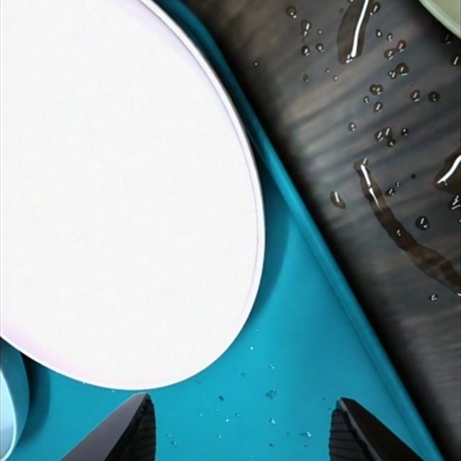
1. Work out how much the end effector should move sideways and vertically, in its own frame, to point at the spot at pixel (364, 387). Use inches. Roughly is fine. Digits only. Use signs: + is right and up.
+2, -2
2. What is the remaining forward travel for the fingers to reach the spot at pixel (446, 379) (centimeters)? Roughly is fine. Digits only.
6
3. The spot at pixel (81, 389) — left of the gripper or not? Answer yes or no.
yes
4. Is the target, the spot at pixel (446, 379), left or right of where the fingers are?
right
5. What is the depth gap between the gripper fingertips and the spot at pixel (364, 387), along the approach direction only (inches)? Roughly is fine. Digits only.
3
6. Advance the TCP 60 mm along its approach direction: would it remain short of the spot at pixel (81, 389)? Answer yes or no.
yes
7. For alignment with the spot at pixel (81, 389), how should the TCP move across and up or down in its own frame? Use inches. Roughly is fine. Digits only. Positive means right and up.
-4, -4
